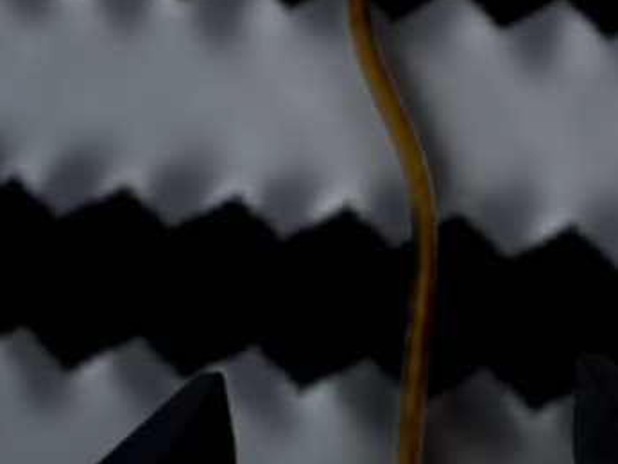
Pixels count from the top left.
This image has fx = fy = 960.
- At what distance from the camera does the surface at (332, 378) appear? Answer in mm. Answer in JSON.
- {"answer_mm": 155}
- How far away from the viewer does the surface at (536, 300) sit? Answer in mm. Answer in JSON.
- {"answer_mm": 155}
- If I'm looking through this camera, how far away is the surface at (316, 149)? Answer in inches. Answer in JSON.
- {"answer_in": 6.4}
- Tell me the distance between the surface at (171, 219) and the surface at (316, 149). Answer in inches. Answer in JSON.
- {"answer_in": 1.1}
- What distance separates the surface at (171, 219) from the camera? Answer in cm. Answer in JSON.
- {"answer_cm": 16.2}
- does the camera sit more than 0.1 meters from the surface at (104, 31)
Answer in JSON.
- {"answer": true}
